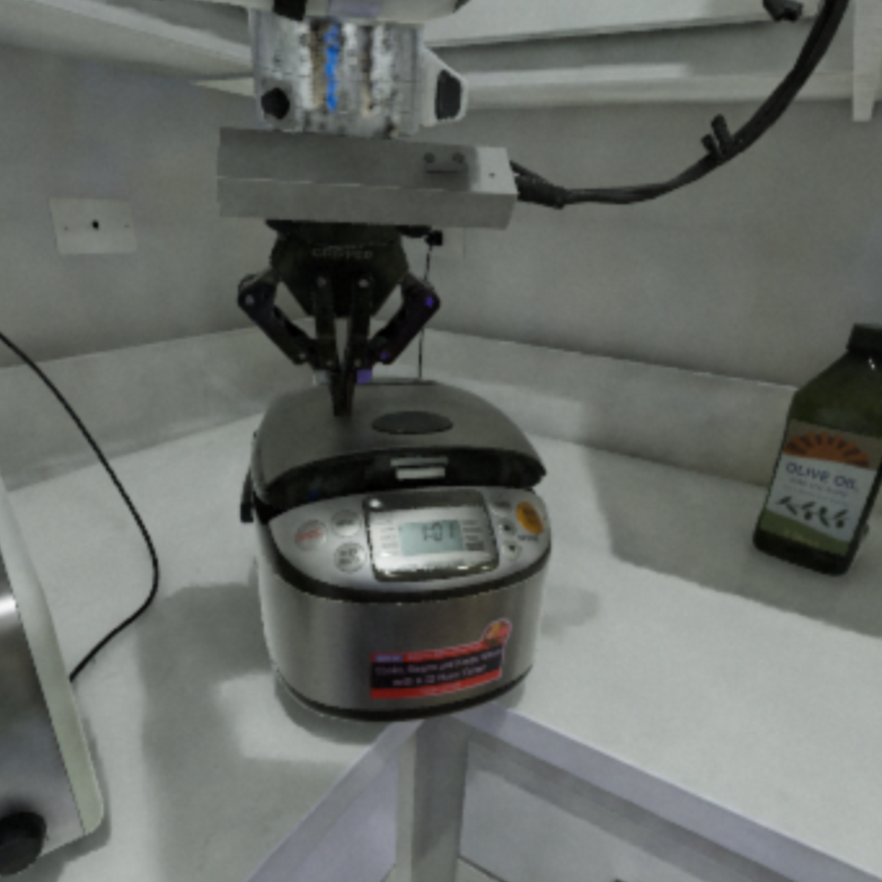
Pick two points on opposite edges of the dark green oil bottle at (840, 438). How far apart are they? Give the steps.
Physical size ≈ 24.6 cm
Opposite edges: (798, 566), (869, 355)
Size in the image = √((869 - 798)² + (566 - 355)²) = 223 px
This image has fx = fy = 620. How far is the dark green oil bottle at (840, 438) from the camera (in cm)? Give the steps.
Depth = focal length × physical size / size in the image = 620 × 24.6 / 223 = 68.4 cm
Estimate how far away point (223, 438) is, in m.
1.031
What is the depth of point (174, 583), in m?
0.642
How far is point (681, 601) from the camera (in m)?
0.657
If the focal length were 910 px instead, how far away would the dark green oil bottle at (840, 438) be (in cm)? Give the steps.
Depth = focal length × physical size / size in the image = 910 × 24.6 / 223 = 100.4 cm
